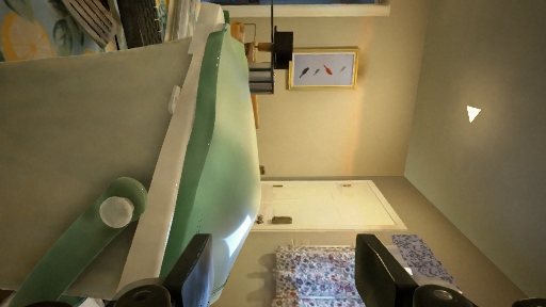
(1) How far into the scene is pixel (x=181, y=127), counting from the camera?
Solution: 14.5 cm.
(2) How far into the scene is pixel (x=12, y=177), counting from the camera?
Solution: 15.7 cm.
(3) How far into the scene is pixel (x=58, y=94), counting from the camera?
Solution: 16.8 cm.
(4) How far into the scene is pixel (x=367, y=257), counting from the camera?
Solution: 9.8 cm.
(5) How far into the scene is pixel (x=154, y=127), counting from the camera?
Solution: 15.5 cm.
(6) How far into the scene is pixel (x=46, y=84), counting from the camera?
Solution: 17.3 cm.
